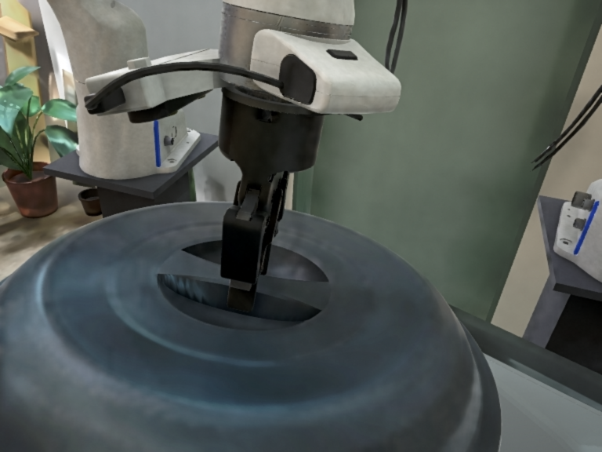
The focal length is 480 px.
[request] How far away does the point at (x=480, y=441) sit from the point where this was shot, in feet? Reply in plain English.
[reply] Measured from the camera, the point at (x=480, y=441) is 1.1 ft away.
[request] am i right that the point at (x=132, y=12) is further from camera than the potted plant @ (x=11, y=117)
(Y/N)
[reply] N
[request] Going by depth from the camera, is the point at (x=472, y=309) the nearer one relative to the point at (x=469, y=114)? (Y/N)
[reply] N
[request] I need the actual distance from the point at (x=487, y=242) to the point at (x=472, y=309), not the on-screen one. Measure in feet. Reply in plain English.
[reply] As the crow flies, the point at (x=487, y=242) to the point at (x=472, y=309) is 0.9 ft.
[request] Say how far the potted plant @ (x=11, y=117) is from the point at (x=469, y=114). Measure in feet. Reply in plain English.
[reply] The real-world distance between the potted plant @ (x=11, y=117) and the point at (x=469, y=114) is approximately 5.5 ft.
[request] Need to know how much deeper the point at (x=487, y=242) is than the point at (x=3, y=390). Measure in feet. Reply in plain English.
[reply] Subtracting the depth of the point at (x=3, y=390) from that of the point at (x=487, y=242) gives 4.1 ft.
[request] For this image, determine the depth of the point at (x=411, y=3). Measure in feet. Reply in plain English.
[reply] The point at (x=411, y=3) has a depth from the camera of 4.5 ft.
